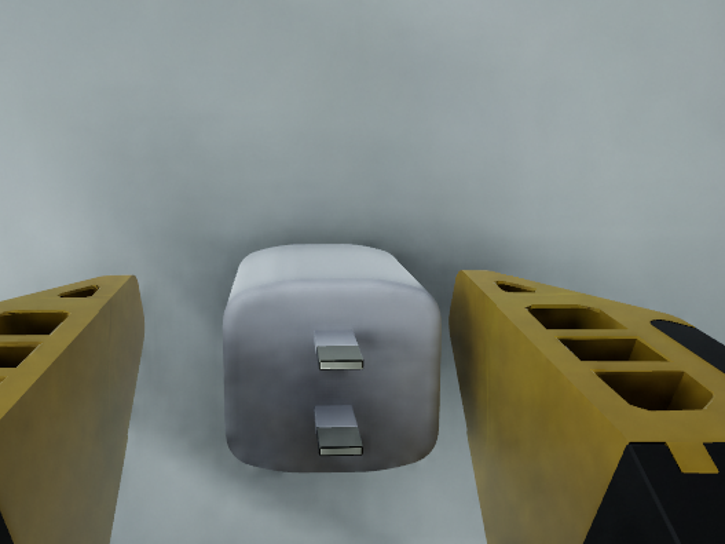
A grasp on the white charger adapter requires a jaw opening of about thirty-five millimetres.
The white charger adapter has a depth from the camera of one hundred fourteen millimetres.
